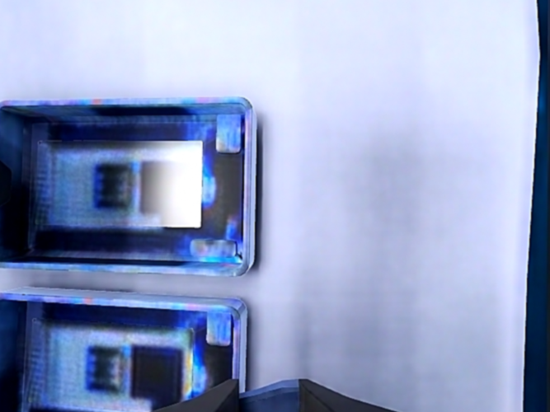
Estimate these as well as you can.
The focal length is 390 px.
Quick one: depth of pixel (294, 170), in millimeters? ~174 mm
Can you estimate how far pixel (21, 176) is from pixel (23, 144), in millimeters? ~15 mm
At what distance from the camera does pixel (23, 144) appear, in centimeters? ~17.5 cm
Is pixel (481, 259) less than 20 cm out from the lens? Yep
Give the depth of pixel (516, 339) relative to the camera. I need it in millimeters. ~163 mm
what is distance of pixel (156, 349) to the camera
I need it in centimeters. ~17.4 cm
